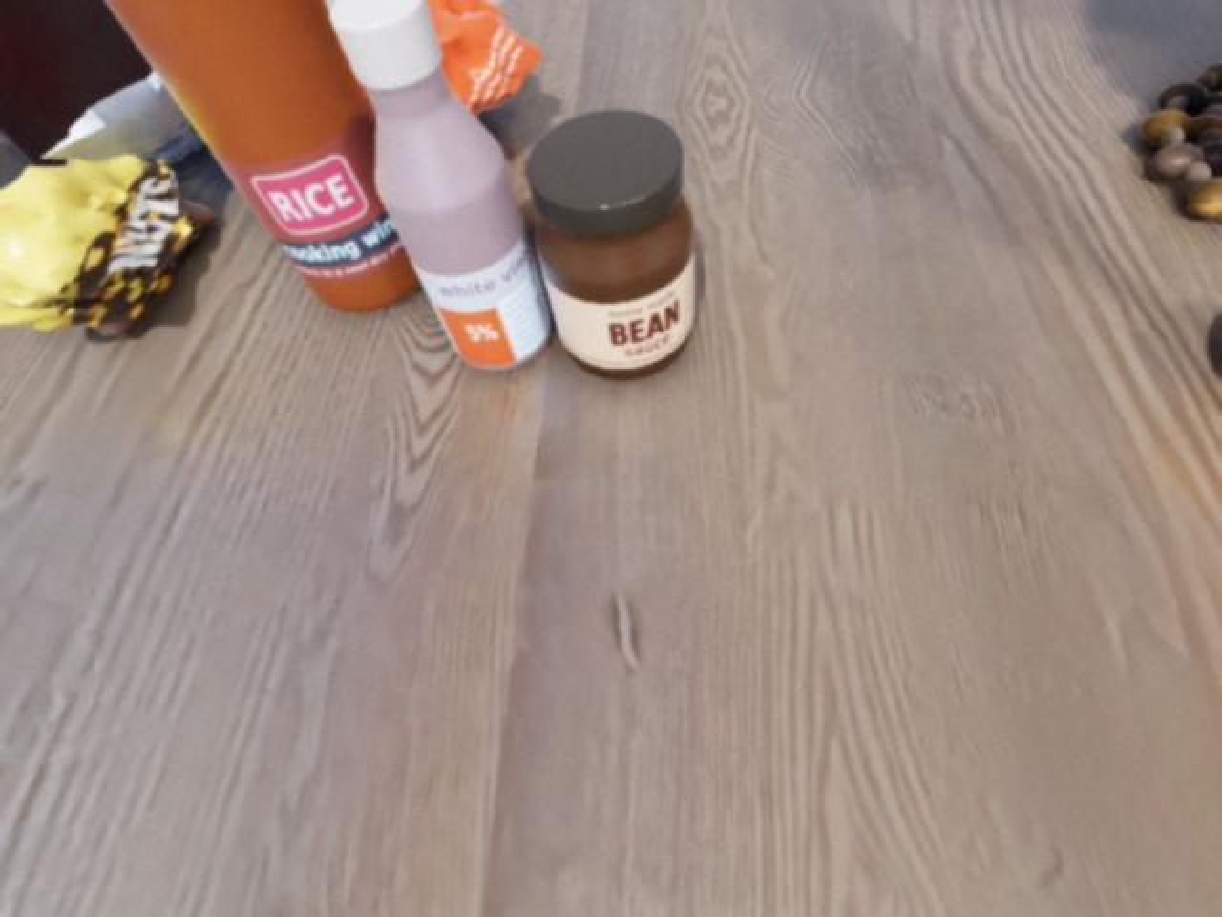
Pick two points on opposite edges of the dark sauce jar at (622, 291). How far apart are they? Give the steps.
Actual span ~ 5.6 cm
Edges: (550, 302), (692, 281)
Apparent span = sqrt((692 - 550)**2 + (302 - 281)**2) = 144 px
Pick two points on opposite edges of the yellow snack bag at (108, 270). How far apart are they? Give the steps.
Actual span ~ 8.3 cm
Edges: (108, 160), (108, 334)
Apparent span = 334 - 160 = 174 px
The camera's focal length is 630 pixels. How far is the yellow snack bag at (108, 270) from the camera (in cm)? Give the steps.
Distance from the camera = focal length * actual span / apparent span = 630 * 8.3 / 174 = 30.1 cm
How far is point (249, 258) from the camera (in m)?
0.347
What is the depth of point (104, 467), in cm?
28.4
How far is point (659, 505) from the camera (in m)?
0.243
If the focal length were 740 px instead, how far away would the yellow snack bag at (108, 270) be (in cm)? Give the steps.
Distance from the camera = focal length * actual span / apparent span = 740 * 8.3 / 174 = 35.3 cm
